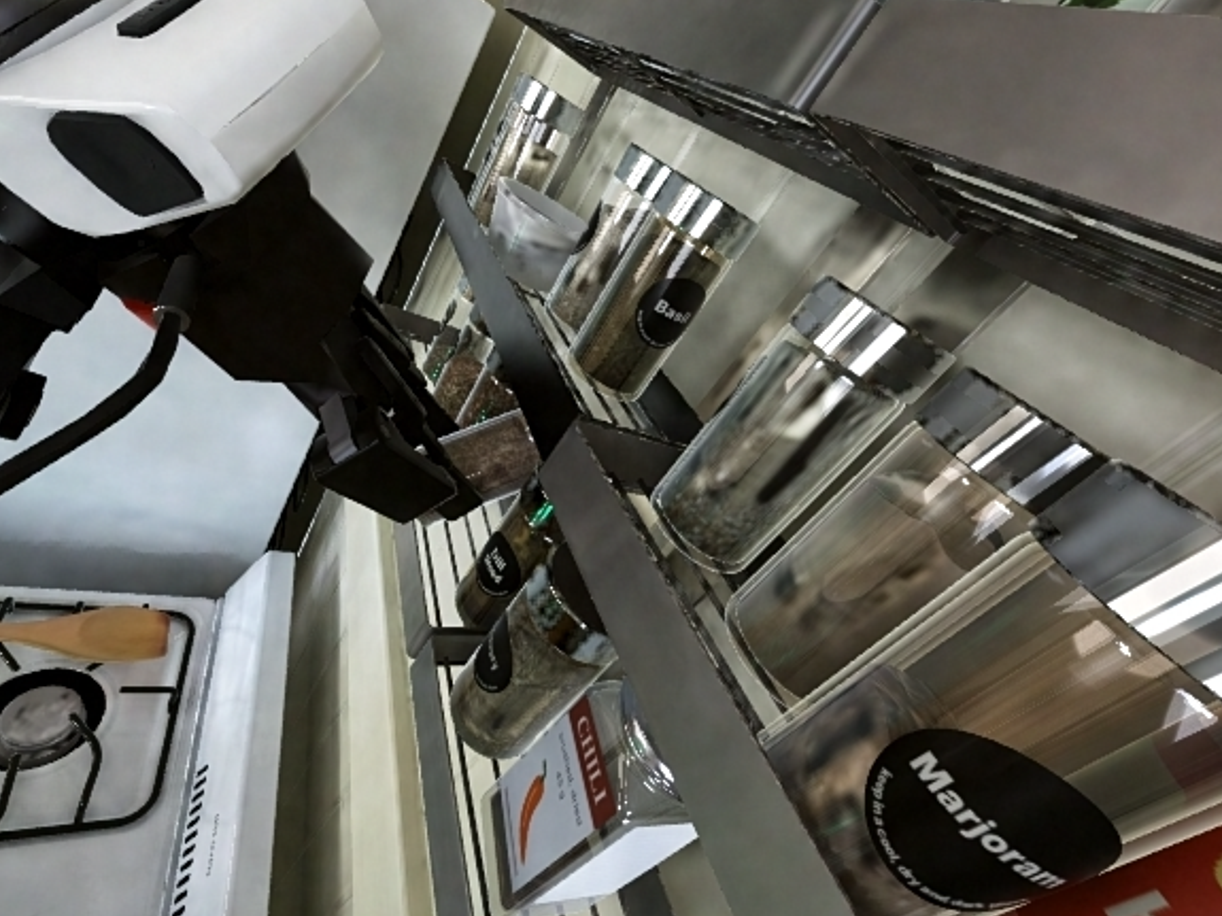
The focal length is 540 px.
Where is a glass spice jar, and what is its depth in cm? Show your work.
Position in the image: (755, 477)
Endpoints: (688, 556), (843, 367)
Apparent span = √((843 - 688)² + (556 - 367)²) = 244 px
Physical span ≈ 7.3 cm
Distance = focal length × physical span / apparent span = 540 × 7.3 / 244 = 16.2 cm
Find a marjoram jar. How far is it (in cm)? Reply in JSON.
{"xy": [1065, 783], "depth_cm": 7.4}
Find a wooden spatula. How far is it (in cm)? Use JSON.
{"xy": [122, 632], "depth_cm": 59.2}
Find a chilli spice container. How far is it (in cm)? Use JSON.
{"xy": [587, 791], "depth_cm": 15.8}
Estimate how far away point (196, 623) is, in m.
0.670
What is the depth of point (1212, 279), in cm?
9.7
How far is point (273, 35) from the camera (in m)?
0.114
